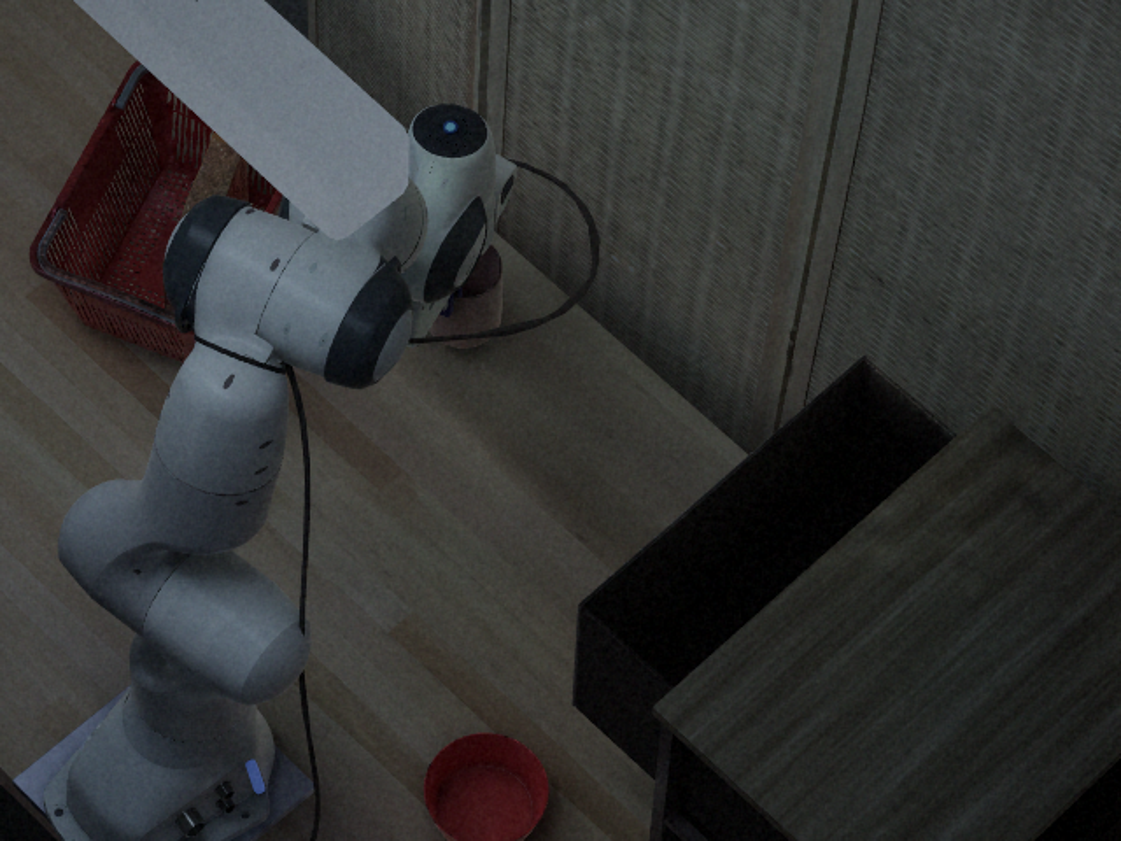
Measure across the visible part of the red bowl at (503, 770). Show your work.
Real span ~ 11.7 cm
Edges: (423, 786), (548, 786)
Apparent span = 548 - 423 = 125 px
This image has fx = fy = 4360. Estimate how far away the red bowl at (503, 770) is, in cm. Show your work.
Distance from the camera = focal length * real span / apparent span = 4360 * 11.7 / 125 = 408.1 cm
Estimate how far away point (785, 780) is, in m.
3.642
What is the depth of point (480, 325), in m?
4.327
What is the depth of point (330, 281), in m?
3.622
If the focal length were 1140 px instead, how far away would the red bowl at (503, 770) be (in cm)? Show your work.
Distance from the camera = focal length * real span / apparent span = 1140 * 11.7 / 125 = 106.7 cm
